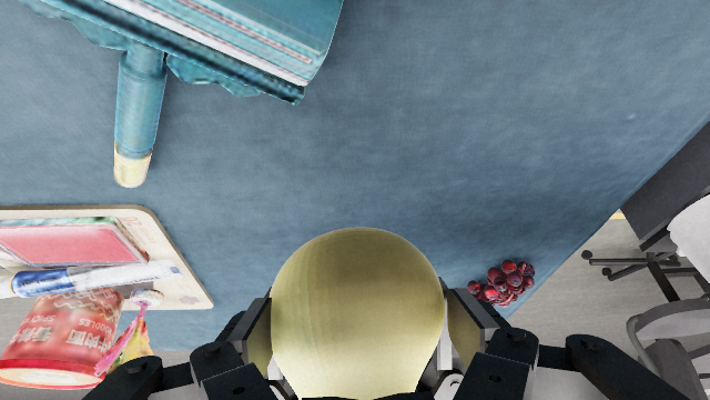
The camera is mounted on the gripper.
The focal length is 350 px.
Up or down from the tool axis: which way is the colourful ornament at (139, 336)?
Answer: down
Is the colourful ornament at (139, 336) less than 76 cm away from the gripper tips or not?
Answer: yes
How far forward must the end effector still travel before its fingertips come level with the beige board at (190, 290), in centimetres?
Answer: ~33.5 cm
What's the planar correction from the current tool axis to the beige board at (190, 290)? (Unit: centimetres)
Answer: 23.1 cm left, then 12.2 cm down
